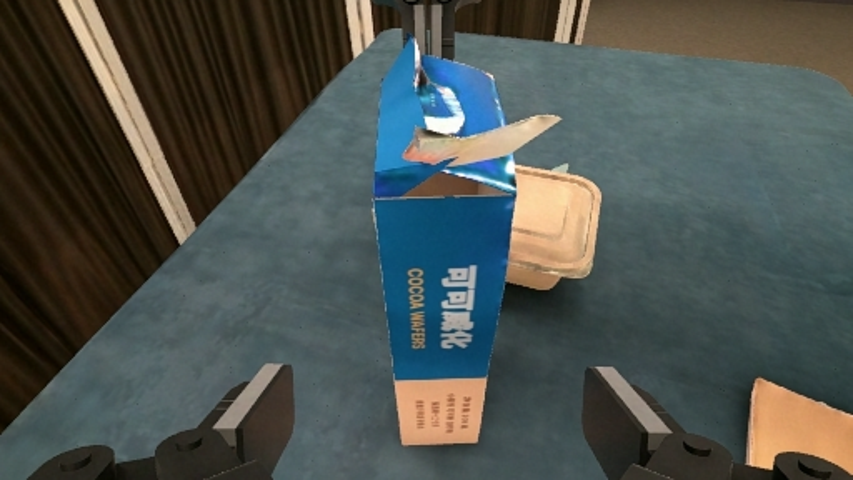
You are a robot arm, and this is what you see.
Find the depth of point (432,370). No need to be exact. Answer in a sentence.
From where the picture was taken, point (432,370) is about 0.25 m away.
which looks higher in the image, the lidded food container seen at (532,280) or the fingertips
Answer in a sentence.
In the image, the lidded food container seen at (532,280) appears higher than the fingertips.
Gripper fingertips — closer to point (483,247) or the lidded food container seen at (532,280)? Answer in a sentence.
Of point (483,247) and the lidded food container seen at (532,280), the fingers are closer to point (483,247).
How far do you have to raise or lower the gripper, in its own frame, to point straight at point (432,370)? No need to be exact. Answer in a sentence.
For the arm to point straight at point (432,370), its up/down shift in the gripper's own frame is 0.04 m down.
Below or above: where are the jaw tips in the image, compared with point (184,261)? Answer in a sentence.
In the image, the jaw tips are below point (184,261).
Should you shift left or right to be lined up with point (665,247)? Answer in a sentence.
With the gripper as reference, point (665,247) sits to the right.
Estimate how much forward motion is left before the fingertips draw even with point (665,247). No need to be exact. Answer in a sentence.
The approach-axis offset between the TCP and point (665,247) is 0.30 m.
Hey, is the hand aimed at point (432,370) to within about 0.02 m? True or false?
False.
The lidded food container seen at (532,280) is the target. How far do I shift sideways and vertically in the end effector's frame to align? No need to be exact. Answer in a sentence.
The alignment correction needed for the lidded food container seen at (532,280) in the gripper frame is 0.08 m to the right and 0.03 m down.
